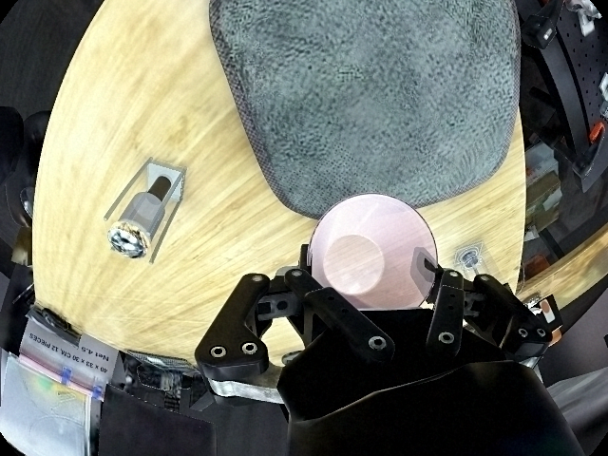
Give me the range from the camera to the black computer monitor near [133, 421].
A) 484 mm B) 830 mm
A

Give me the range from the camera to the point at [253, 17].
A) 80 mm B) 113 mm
B

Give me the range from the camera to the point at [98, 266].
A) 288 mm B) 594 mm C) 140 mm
A

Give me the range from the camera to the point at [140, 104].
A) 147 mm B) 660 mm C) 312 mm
A

